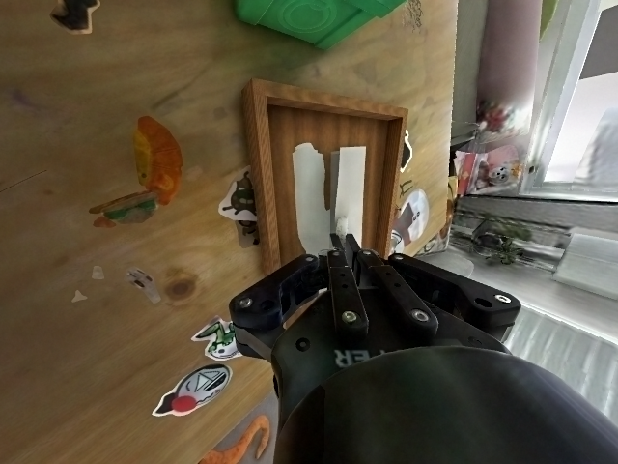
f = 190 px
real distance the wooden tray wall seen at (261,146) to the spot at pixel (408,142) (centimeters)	21.0
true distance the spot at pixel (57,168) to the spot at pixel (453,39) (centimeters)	39.7
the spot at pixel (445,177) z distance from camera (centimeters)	32.5
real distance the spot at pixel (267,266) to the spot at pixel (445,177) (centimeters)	33.7
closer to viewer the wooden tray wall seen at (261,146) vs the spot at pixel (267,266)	wooden tray wall seen at (261,146)
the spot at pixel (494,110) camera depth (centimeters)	90.0
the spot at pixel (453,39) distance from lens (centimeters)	23.5
